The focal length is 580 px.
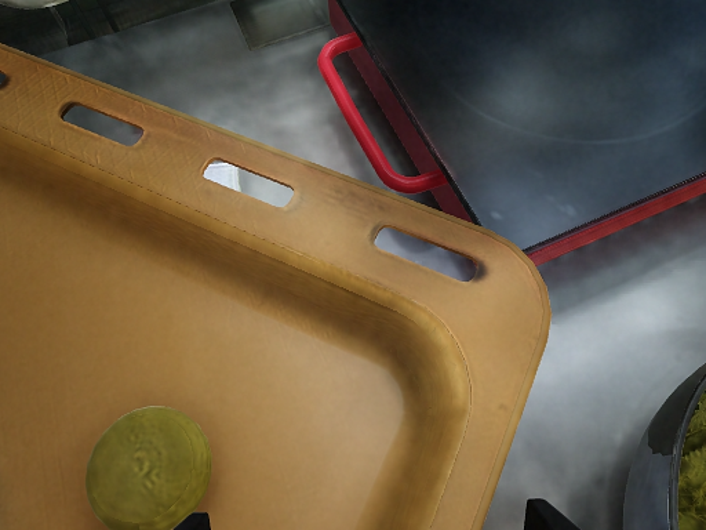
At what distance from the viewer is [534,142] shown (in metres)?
0.342

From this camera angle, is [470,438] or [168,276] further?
[168,276]

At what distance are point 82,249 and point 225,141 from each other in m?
0.071

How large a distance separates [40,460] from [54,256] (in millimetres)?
77

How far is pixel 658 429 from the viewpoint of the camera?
10.74 inches

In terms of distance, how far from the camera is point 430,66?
371 mm

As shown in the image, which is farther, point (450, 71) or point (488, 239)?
point (450, 71)

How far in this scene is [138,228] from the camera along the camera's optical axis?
0.744ft

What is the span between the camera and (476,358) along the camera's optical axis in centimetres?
18.2

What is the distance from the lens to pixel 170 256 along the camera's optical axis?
0.739 ft

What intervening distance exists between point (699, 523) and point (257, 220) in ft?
0.831

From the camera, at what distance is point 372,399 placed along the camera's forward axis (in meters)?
0.199

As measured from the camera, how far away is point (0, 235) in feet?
0.766

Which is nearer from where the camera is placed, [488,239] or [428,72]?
[488,239]

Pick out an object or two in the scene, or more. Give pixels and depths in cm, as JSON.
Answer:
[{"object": "dough ball", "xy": [164, 487], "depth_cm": 17.1}]

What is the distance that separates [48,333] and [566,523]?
19.1 cm

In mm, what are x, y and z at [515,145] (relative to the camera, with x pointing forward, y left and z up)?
(342, -95, 70)

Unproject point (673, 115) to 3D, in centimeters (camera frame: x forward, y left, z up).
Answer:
(34.6, -19.0, 8.9)
